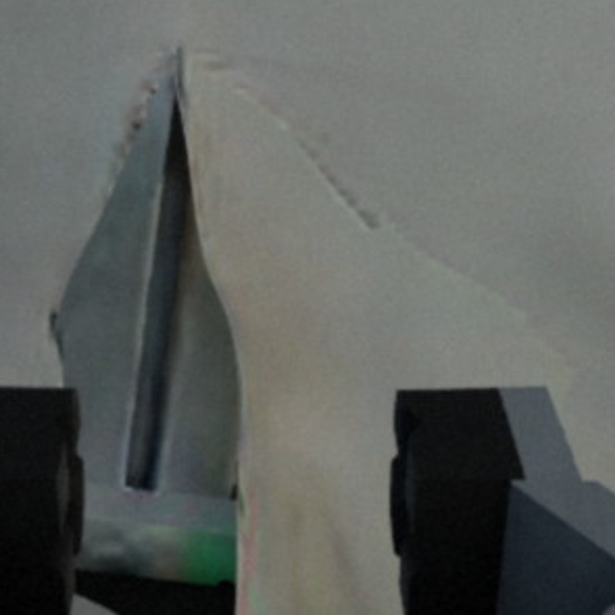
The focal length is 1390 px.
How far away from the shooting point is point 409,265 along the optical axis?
46.6cm

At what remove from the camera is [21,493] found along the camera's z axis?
122 millimetres

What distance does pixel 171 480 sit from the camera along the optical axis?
0.512m

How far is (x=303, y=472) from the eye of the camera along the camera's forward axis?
49.8 centimetres

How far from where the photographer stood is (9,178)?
1.458ft

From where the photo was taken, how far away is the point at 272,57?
426mm

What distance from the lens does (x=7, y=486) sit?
121mm
